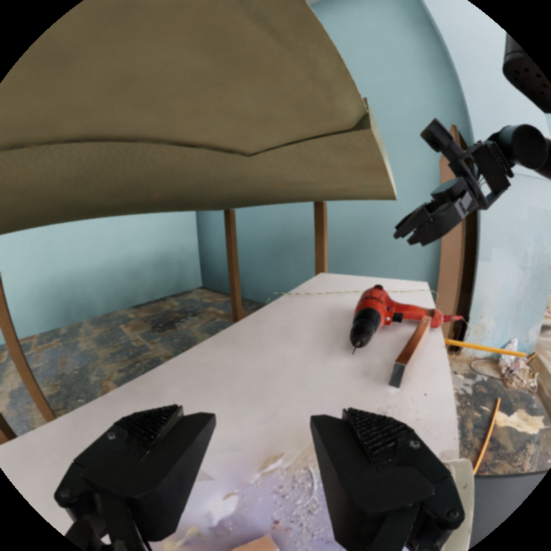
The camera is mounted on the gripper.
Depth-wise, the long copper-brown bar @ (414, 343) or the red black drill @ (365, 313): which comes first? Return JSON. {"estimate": "long copper-brown bar"}
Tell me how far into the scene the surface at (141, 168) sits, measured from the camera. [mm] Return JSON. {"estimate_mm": 310}
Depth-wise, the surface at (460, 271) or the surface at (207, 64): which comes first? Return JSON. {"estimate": "surface at (207, 64)"}
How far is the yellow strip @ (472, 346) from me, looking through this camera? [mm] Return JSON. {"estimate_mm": 384}
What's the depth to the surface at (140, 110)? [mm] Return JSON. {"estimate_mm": 143}
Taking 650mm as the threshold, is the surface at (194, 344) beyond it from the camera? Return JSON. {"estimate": true}
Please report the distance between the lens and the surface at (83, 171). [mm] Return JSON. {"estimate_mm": 239}
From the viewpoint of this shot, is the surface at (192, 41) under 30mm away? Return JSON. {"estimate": false}
